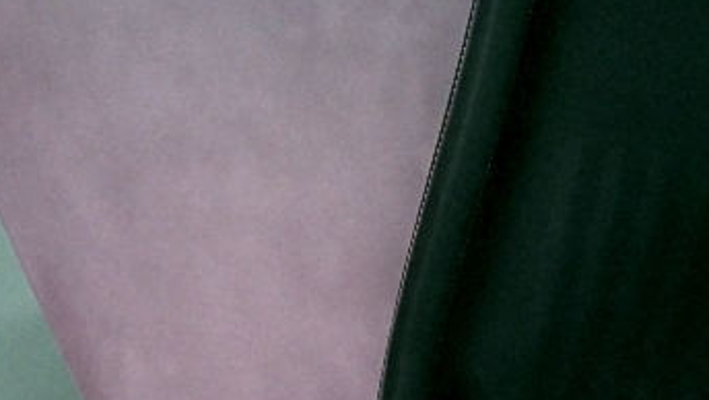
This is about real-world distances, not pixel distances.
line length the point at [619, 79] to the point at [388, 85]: 0.053 m
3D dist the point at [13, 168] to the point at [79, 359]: 0.046 m
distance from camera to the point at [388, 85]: 0.192 m
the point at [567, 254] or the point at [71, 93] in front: the point at [567, 254]
